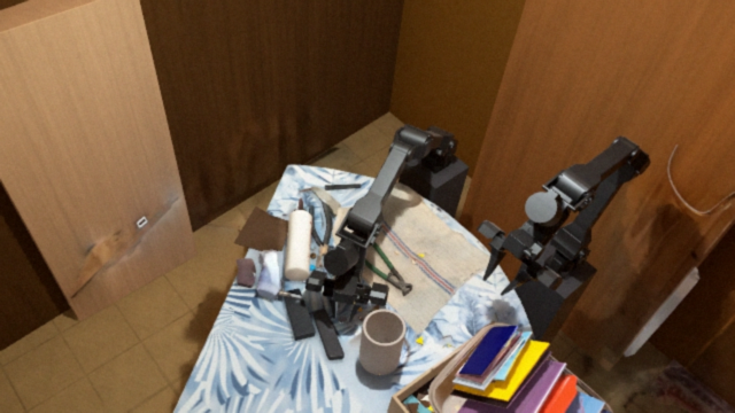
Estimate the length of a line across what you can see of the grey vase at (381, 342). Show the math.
Actual size ≈ 8.7 cm
Opposite edges: (360, 338), (401, 346)
Size in pixels = √((401 - 360)² + (346 - 338)²) = 42 px
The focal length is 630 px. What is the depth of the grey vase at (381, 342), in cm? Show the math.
Distance = focal length · actual size / size in pixels = 630 · 8.7 / 42 = 130.5 cm
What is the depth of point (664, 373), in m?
2.276
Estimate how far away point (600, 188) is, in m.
1.423
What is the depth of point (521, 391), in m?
1.231
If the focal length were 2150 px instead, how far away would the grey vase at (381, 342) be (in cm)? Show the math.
Distance = focal length · actual size / size in pixels = 2150 · 8.7 / 42 = 445.4 cm
